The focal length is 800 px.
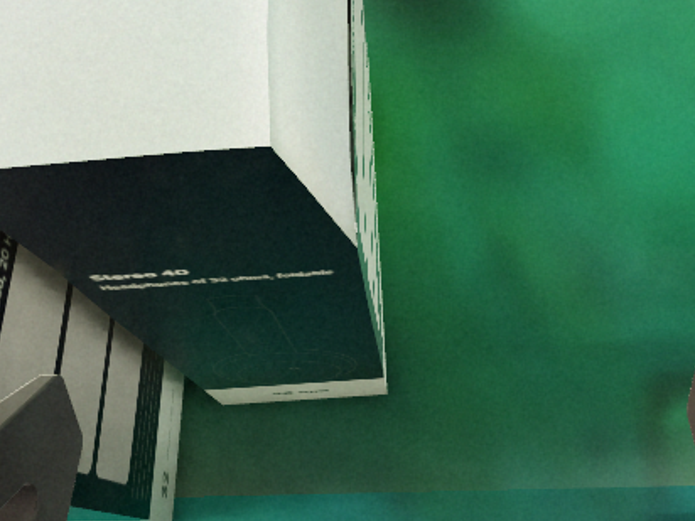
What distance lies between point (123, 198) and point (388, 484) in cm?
29.1

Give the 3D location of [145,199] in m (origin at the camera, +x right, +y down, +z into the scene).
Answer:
(-0.053, -0.016, 0.212)

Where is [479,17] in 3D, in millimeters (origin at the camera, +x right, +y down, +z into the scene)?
(95, -174, 560)

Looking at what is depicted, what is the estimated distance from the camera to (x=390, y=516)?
44.6cm

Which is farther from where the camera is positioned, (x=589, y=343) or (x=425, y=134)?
(x=425, y=134)

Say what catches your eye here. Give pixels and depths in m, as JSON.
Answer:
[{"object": "black-white box", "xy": [172, 44], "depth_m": 0.199}]

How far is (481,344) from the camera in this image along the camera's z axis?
0.476 metres

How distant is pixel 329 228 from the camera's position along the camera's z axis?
23.5 centimetres

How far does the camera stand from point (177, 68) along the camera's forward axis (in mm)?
197

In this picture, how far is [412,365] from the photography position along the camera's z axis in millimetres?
474

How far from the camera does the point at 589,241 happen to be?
0.494 meters

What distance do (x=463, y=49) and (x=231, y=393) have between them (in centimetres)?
28.5

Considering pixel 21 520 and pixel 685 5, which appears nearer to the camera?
pixel 21 520

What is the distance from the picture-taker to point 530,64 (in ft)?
1.781

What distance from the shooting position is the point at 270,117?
19.1cm

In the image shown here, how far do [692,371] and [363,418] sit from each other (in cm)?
19.3

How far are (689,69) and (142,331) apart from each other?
411 mm

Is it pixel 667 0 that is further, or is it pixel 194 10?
pixel 667 0
